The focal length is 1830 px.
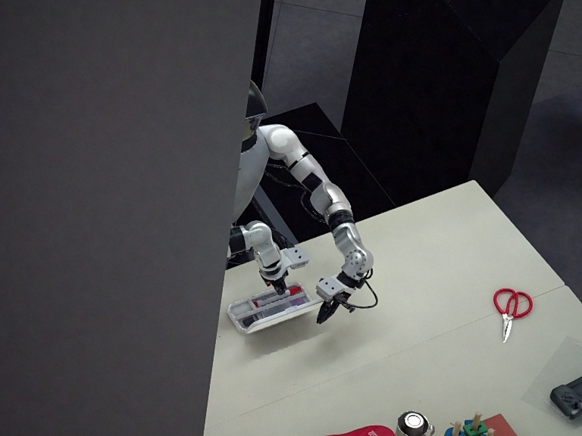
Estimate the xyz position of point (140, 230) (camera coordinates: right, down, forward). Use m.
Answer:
(-0.230, 0.019, 2.805)

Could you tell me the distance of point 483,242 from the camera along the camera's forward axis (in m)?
4.717

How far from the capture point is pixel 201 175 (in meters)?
2.785

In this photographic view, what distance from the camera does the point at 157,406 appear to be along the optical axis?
3207 mm

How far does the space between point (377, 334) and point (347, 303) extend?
0.225 metres

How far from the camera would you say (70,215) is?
2.688m

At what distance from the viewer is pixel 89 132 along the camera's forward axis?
8.441 feet

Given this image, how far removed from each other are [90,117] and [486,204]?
239.1cm

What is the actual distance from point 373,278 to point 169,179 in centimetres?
189.9

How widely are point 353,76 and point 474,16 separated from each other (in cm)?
71.8

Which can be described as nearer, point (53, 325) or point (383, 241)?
point (53, 325)

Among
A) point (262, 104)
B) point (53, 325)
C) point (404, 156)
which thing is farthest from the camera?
point (404, 156)

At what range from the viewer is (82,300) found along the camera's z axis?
9.383ft

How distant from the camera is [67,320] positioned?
2.878 meters

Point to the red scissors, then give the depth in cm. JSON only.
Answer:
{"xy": [505, 322], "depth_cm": 454.1}

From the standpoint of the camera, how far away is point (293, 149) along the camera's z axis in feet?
14.556

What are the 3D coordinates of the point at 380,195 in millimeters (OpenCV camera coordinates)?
(284, -71, 5833)

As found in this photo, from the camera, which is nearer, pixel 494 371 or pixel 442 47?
pixel 494 371
